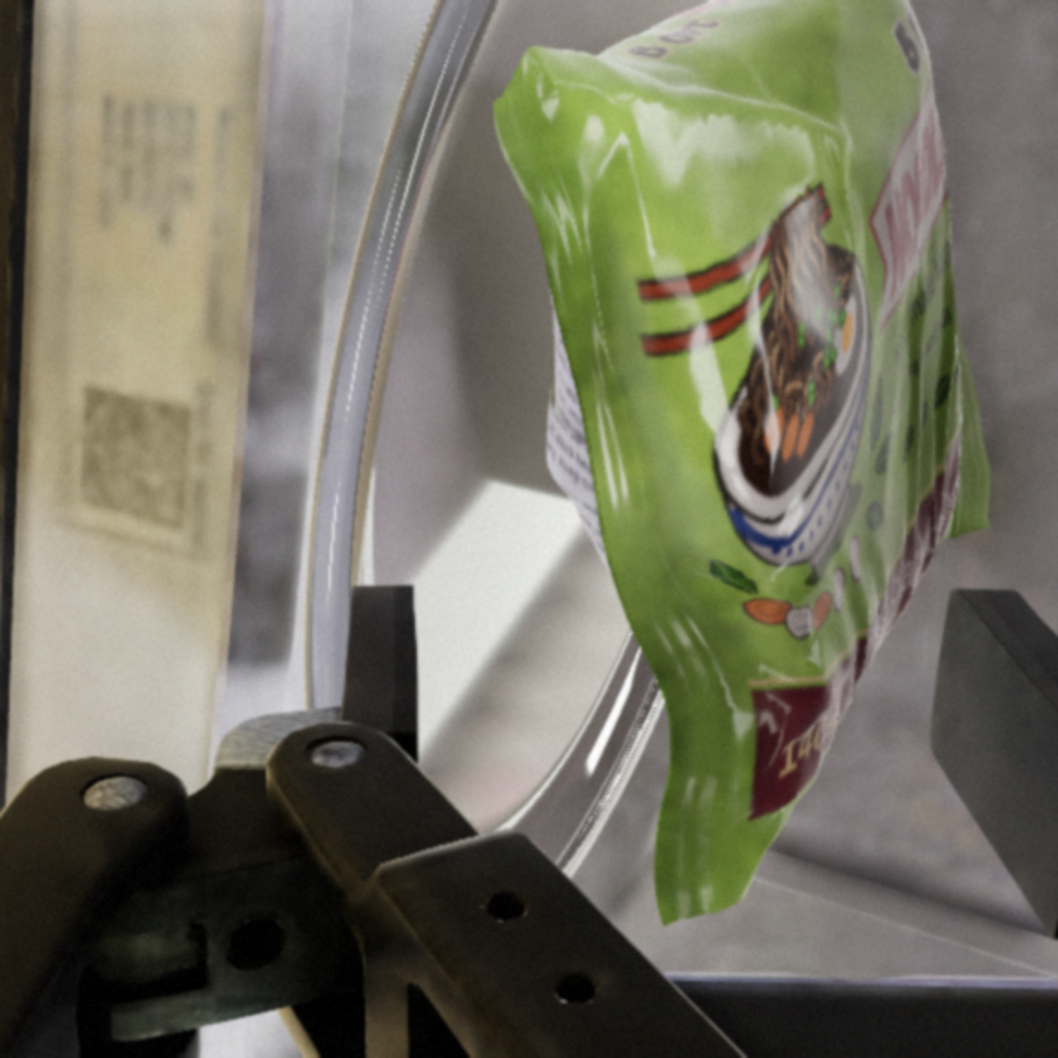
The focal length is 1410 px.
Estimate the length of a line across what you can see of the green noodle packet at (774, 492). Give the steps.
True size ≈ 13.6 cm
Edge pixels: (699, 5), (818, 773)
Apparent size = √((818 - 699)² + (773 - 5)²) = 777 px
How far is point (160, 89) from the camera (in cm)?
15.7
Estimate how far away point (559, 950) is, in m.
0.089
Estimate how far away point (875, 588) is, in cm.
26.8
